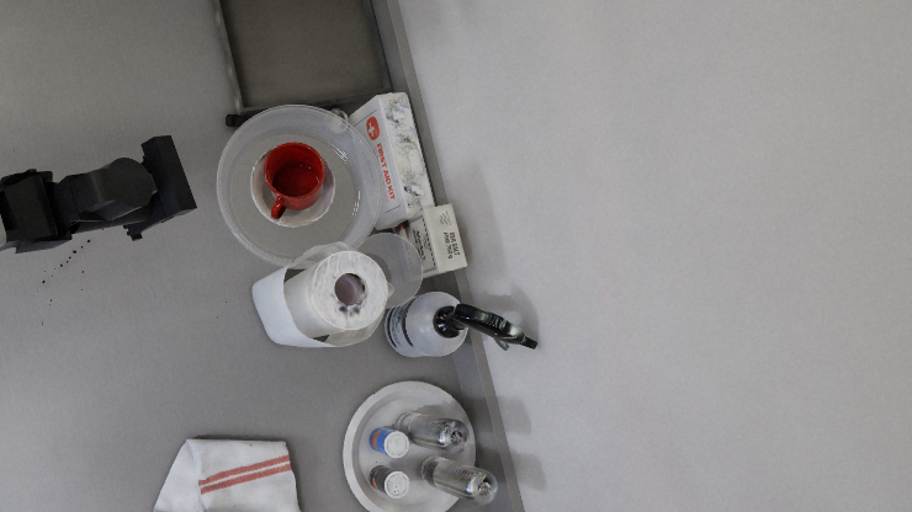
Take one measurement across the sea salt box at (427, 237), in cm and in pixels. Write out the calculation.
Real size: about 10.1 cm
Edge pixels: (419, 211), (438, 274)
Apparent size = sqrt((438 - 419)^2 + (274 - 211)^2) = 66 px
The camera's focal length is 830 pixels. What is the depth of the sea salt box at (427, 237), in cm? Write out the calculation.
Distance = focal length * real size / apparent size = 830 * 10.1 / 66 = 127.0 cm
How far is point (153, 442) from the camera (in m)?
1.244
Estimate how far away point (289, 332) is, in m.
1.128
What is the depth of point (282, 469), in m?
1.277
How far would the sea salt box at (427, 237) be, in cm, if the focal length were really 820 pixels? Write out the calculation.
Distance = focal length * real size / apparent size = 820 * 10.1 / 66 = 125.5 cm
